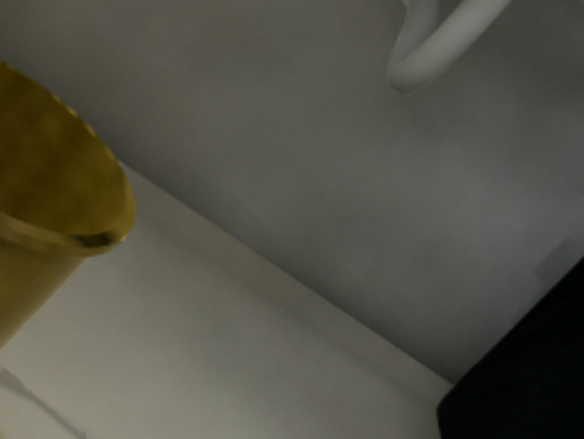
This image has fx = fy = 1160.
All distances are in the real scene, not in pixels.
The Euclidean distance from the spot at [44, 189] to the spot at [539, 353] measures 2.8 feet.
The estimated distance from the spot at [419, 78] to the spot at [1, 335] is 2.1 feet.
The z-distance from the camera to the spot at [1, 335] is 3.0 feet.
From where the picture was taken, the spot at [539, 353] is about 5.3 feet away.
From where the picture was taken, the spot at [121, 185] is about 3.2 feet away.
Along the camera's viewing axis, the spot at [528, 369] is 5.3 feet out.
